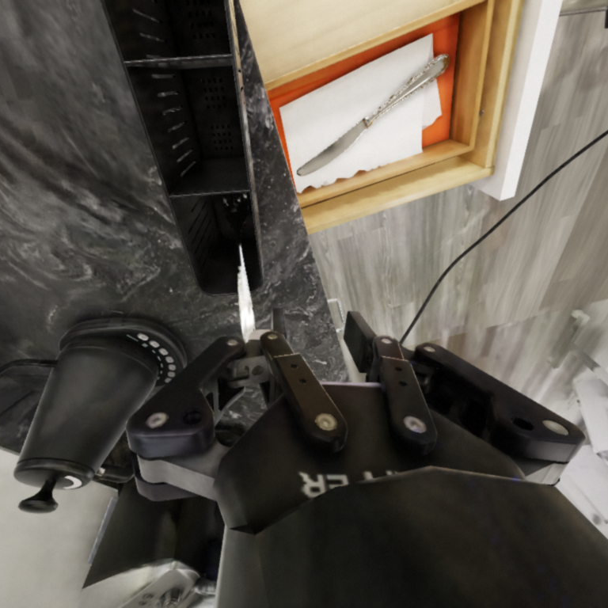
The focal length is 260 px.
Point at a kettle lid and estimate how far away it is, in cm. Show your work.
Position in the image: (39, 471)
Endpoints: (53, 459), (53, 511)
Apparent size = 511 - 459 = 52 px
True size: about 5.8 cm
Depth = focal length * true size / apparent size = 260 * 5.8 / 52 = 29.0 cm
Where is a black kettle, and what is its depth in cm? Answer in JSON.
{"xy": [92, 393], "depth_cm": 34.3}
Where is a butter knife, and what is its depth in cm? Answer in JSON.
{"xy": [338, 148], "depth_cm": 39.2}
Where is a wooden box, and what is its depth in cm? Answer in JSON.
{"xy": [469, 43], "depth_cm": 31.2}
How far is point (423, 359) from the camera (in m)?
0.120
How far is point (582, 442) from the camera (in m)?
0.078
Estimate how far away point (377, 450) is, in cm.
7.3
